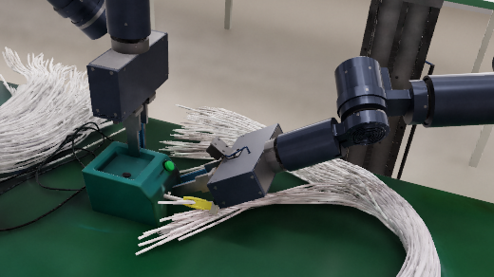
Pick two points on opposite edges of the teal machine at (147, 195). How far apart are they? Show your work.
Real span ≈ 11.7 cm
Endpoints: (141, 222), (159, 152)
Span in pixels = sqrt((159 - 141)^2 + (222 - 152)^2) = 72 px
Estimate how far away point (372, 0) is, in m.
1.04
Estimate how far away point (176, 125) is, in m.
1.01
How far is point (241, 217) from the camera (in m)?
0.81
